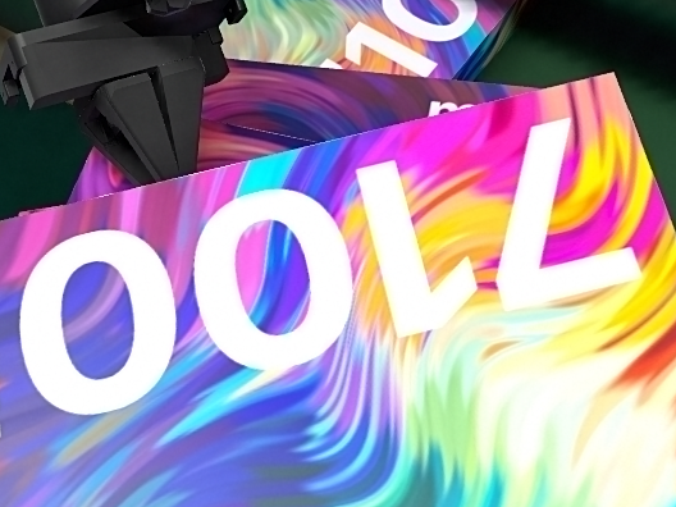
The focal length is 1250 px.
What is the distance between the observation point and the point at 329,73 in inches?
26.67

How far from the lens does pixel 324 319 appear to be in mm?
453

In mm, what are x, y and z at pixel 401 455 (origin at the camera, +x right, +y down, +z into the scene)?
(22, 69, 427)

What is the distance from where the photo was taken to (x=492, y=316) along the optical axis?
44.5cm

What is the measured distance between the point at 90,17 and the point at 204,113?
0.543 ft

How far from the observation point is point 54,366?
459 mm

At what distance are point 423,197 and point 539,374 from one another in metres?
0.08

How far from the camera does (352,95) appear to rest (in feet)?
2.19

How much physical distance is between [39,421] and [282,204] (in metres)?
0.12

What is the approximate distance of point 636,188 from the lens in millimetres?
461

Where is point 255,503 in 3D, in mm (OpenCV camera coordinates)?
(-28, 85, 426)

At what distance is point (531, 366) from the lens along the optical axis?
43.5 cm

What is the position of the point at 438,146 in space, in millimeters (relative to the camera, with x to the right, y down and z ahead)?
(39, -41, 480)

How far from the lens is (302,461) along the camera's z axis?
43.0 cm

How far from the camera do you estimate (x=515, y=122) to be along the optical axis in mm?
481
